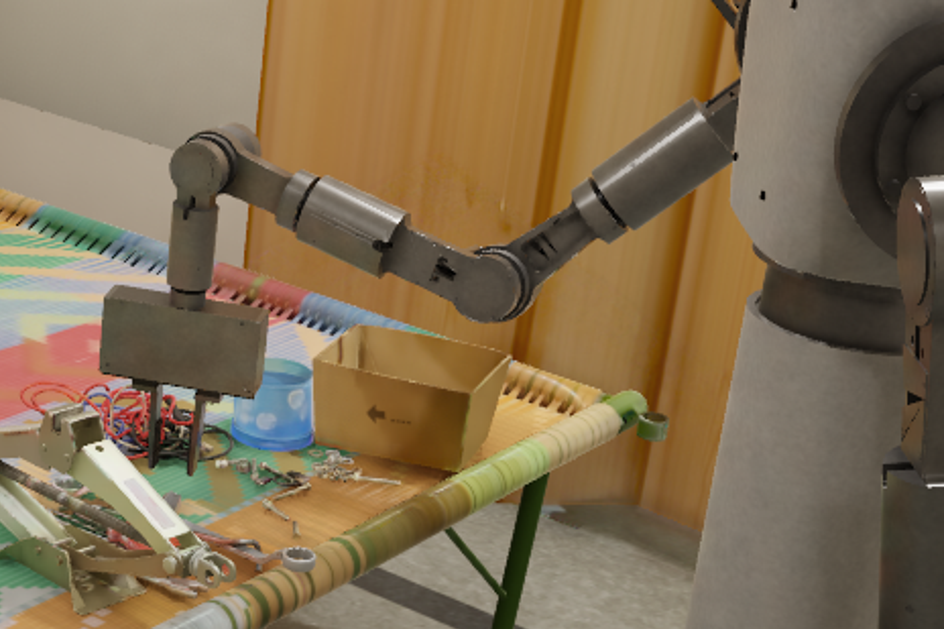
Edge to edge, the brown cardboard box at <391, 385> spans 22 cm.
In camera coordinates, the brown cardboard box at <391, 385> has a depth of 223 cm.
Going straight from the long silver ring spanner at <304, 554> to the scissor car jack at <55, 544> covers 24 cm.
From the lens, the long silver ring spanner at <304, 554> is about 196 cm away.
